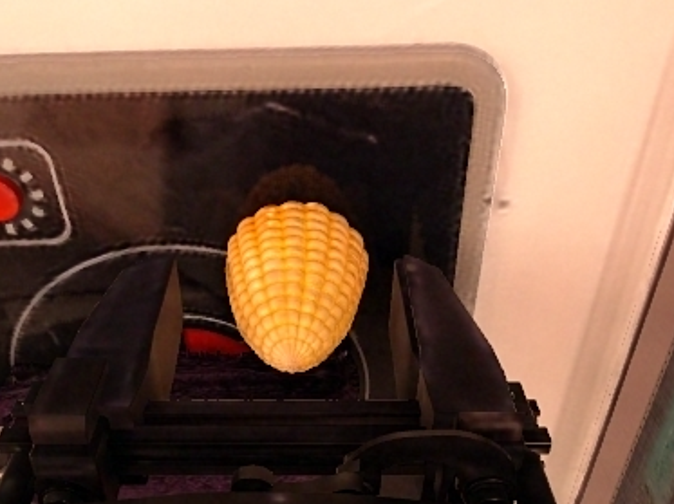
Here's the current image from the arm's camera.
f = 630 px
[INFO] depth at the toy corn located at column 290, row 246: 14 centimetres
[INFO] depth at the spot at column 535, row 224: 17 centimetres
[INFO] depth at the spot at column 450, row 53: 14 centimetres
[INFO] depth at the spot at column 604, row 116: 15 centimetres
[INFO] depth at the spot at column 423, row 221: 16 centimetres
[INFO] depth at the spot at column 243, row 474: 10 centimetres
